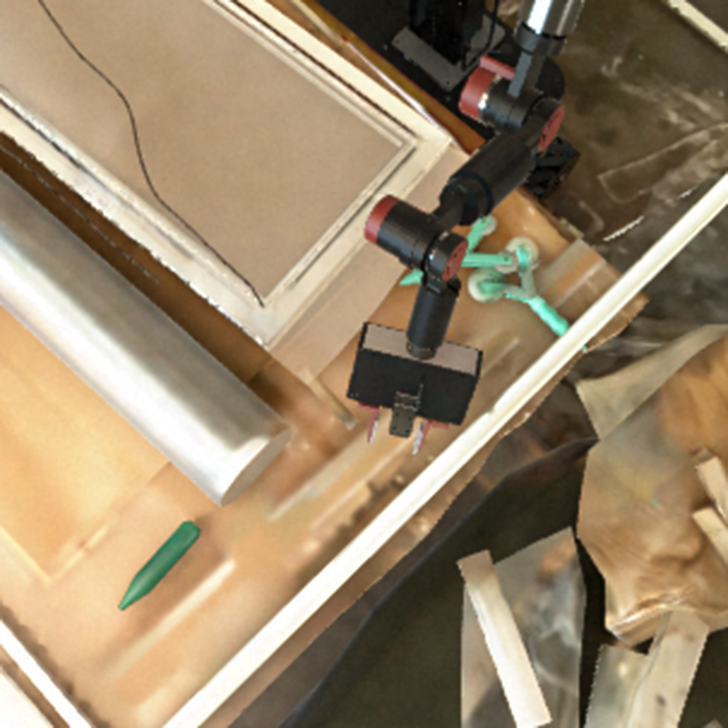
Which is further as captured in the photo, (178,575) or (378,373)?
(178,575)

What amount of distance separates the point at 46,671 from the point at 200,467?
1.059 ft

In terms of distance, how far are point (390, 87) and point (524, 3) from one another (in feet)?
1.106

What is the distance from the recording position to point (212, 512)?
1222 mm

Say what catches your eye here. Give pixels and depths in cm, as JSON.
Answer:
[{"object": "grey roll", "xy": [162, 409], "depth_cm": 114.5}]

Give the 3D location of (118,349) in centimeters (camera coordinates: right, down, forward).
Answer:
(-30.0, -1.8, 116.1)

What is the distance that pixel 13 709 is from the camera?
3.768ft

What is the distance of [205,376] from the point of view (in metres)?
1.164

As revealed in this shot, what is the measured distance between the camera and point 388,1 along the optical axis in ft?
6.885

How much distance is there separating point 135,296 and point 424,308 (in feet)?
1.384

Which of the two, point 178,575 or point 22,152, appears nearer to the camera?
point 178,575

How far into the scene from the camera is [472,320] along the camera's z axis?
50.37 inches

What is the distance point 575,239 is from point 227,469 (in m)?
0.577

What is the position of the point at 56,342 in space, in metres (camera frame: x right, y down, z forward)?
(-0.385, -0.027, 1.191)

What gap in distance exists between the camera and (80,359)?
1.179m

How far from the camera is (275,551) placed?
1208 mm

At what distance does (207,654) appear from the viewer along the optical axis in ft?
3.863

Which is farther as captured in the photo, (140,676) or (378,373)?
(140,676)
